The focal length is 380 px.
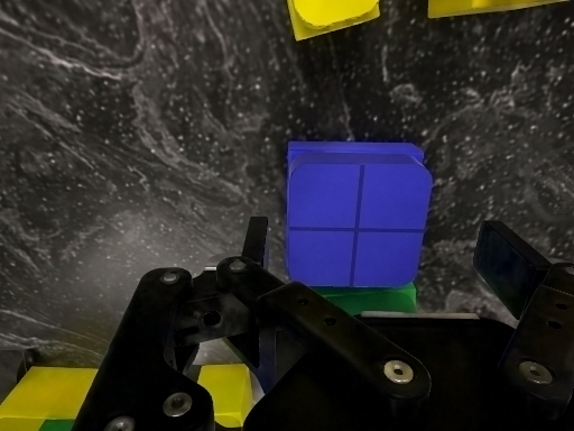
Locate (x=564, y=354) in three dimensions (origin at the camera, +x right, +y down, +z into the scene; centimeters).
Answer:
(5.5, 2.7, 7.6)

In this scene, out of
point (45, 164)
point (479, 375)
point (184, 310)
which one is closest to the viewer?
point (479, 375)

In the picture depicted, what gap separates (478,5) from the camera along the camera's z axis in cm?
10.2

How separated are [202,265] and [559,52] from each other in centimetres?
20.8

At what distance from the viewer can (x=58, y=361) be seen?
0.254 metres

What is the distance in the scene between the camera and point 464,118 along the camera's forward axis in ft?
0.614

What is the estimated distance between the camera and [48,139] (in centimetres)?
19.4

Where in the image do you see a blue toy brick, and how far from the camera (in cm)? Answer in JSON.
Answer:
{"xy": [333, 185], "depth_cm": 16.3}

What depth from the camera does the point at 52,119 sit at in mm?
190

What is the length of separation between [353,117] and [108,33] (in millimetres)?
120

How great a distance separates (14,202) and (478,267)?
0.768 ft

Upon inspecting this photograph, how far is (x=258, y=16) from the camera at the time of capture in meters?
0.171

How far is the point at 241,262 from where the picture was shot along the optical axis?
11.6 centimetres

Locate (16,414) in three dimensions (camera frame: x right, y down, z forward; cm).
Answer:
(-15.7, 11.5, 22.2)

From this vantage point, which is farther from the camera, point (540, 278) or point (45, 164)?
point (45, 164)

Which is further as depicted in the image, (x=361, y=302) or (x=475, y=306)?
(x=475, y=306)

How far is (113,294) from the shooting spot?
0.232 meters
